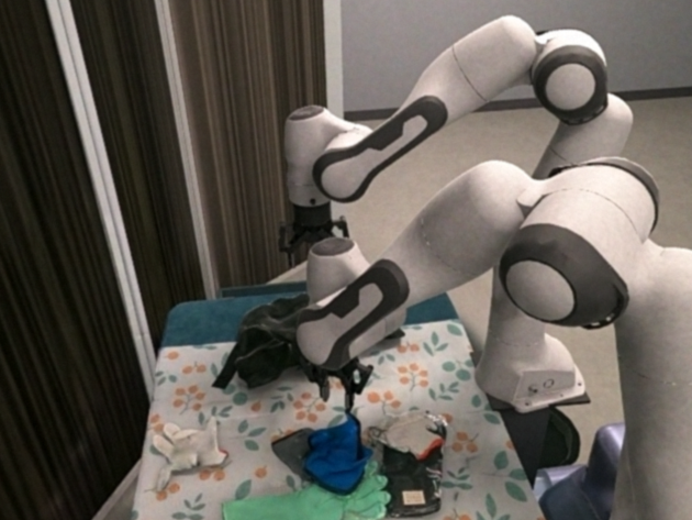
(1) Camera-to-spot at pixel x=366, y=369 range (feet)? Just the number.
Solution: 3.6
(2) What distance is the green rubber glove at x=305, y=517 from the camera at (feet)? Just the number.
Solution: 3.5
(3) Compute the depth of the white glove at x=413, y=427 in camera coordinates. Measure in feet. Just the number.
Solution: 3.9
